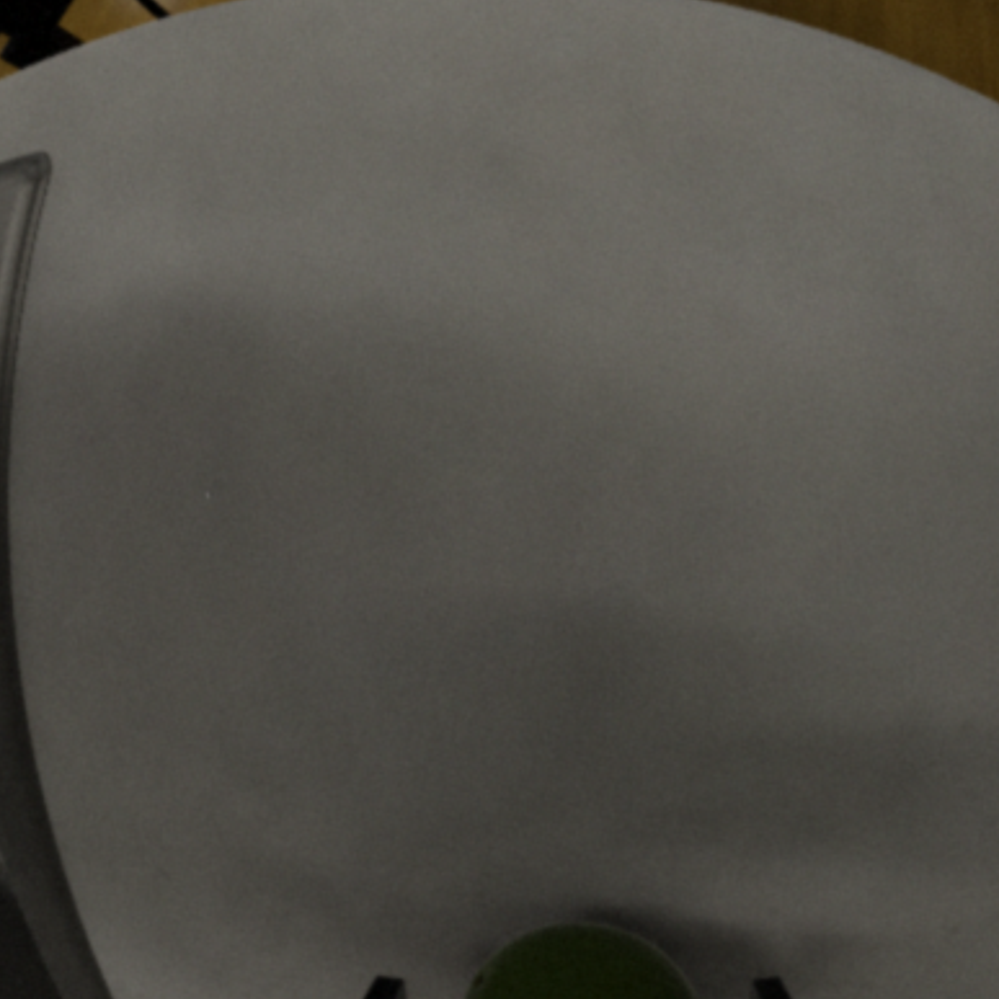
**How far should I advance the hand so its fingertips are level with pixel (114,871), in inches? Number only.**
0.7

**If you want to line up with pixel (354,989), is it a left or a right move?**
left

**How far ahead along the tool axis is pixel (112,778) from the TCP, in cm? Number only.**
0.6

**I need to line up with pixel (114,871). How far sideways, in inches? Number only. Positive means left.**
+6.4

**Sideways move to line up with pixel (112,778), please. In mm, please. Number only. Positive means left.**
+145

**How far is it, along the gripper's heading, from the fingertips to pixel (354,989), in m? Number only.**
0.023

